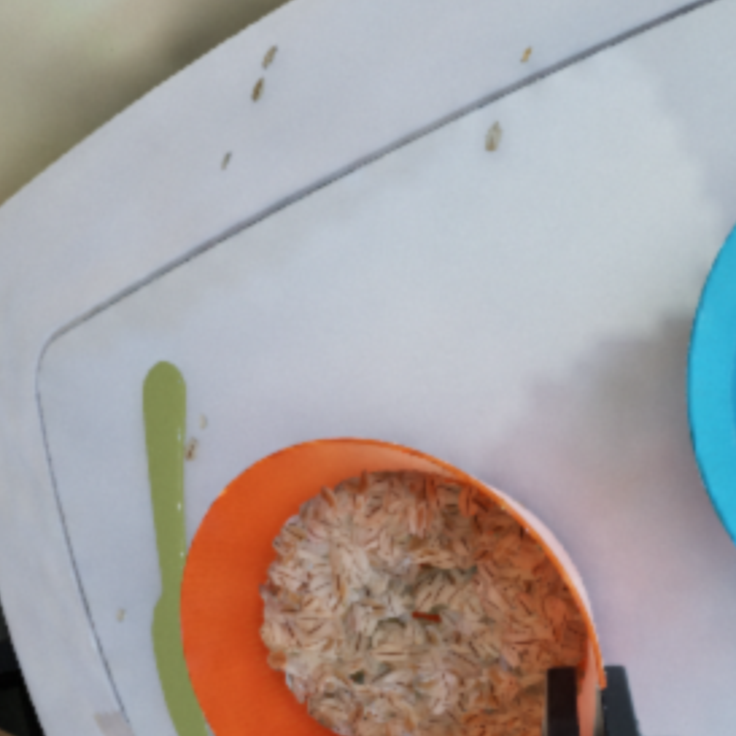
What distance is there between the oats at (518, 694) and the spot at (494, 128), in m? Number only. 0.177
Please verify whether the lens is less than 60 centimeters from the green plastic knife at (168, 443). yes
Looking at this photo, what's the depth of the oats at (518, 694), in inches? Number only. 7.3
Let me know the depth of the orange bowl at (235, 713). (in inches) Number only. 7.7
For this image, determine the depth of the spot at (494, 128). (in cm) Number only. 21.4
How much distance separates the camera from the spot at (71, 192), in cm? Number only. 31.9
